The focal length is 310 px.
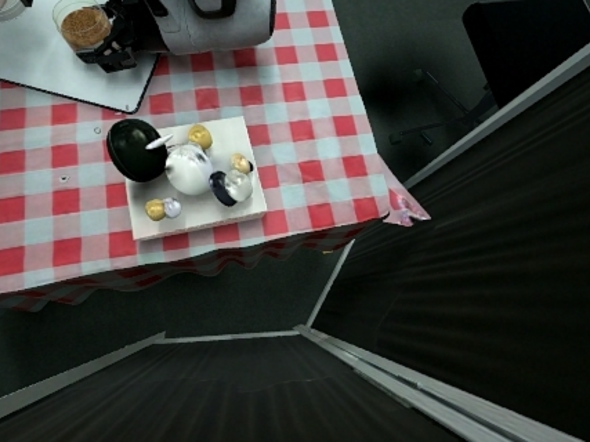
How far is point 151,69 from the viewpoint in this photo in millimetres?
543

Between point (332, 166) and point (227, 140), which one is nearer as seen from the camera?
point (227, 140)

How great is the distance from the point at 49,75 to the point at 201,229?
1.277 ft

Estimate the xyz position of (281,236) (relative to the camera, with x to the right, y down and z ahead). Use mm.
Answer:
(-24, 26, 508)

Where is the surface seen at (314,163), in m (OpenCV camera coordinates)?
(0.033, -0.103, 0.552)

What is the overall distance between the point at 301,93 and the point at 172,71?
0.246 m

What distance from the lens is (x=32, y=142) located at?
0.481 meters

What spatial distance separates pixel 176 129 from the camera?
48.6cm

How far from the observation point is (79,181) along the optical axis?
480mm

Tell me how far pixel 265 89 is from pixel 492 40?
0.881 m

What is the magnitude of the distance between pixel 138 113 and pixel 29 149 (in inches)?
7.25

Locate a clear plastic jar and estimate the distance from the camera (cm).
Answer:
(76,32), 46.6 cm

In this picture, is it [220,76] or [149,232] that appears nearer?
[149,232]

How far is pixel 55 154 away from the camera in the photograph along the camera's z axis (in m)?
0.485

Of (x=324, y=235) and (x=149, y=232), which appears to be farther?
(x=324, y=235)

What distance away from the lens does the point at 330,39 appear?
626mm

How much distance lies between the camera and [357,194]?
0.546 meters

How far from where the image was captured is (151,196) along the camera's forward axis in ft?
1.487
